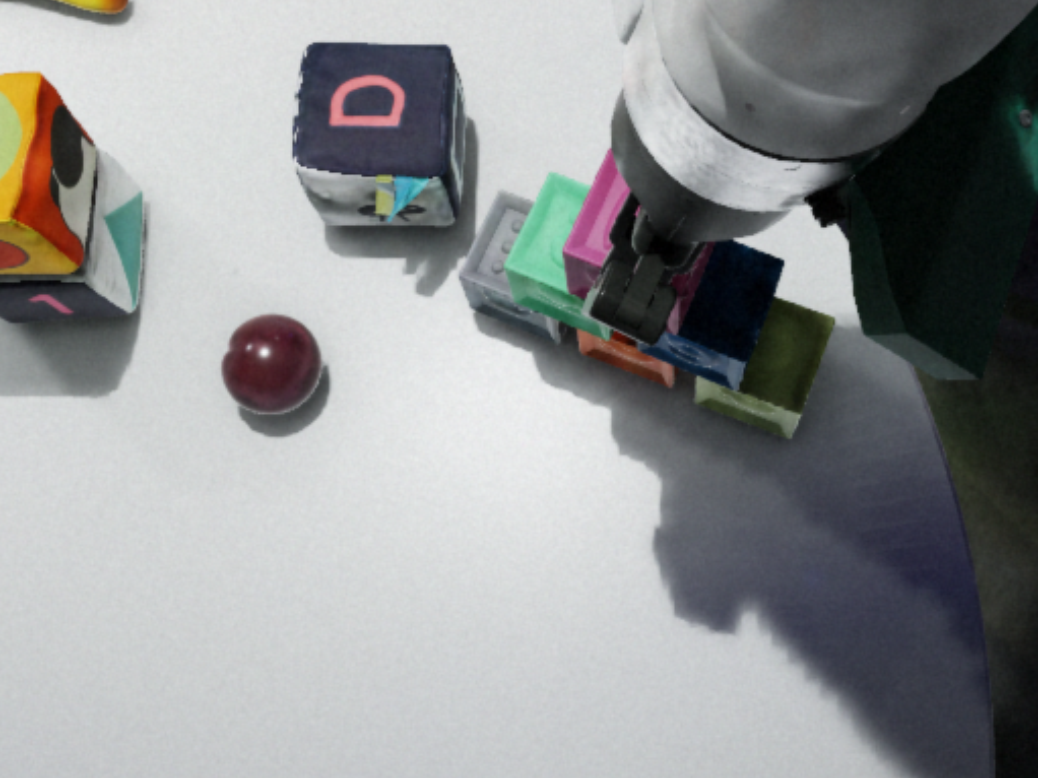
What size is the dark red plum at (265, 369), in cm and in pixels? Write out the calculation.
Actual size ≈ 5.2 cm
Endpoints: (235, 400), (306, 329)
Size in the image = √((306 − 235)² + (400 − 329)²) = 100 px
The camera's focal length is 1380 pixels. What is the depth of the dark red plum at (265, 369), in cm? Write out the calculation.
Distance = focal length × actual size ÷ size in the image = 1380 × 5.2 ÷ 100 = 71.8 cm
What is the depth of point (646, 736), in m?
0.680
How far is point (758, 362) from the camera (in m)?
0.688
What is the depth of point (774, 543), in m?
0.708
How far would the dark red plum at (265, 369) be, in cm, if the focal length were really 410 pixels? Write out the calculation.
Distance = focal length × actual size ÷ size in the image = 410 × 5.2 ÷ 100 = 21.3 cm
